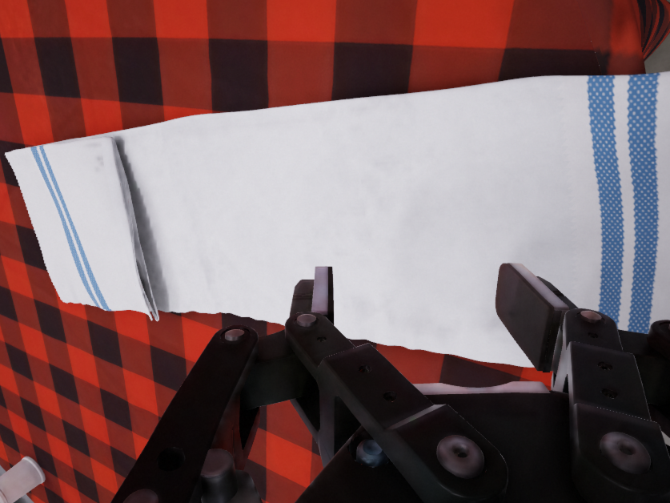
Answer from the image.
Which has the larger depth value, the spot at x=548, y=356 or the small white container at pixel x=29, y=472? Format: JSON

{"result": "small white container at pixel x=29, y=472"}

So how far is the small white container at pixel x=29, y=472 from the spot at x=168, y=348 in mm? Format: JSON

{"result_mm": 396}

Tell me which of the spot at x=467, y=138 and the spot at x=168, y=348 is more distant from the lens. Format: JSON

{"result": "spot at x=168, y=348"}

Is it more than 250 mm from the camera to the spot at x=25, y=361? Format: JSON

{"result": true}

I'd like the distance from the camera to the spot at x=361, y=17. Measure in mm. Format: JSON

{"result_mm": 204}

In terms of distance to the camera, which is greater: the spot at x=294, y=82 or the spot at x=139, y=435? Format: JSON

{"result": "spot at x=139, y=435"}

